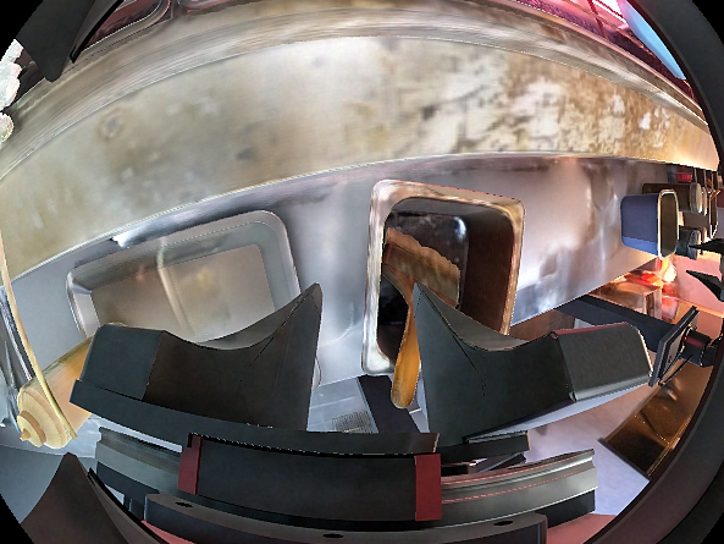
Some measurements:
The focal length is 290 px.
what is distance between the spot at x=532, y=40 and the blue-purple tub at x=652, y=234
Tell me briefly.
About 49.7 cm.
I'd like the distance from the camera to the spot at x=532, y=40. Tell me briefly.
Estimated at 11.1 cm.
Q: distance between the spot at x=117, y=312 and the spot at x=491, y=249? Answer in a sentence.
I get 46.3 cm.
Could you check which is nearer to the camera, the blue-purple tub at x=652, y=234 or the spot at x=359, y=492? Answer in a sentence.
That's the spot at x=359, y=492.
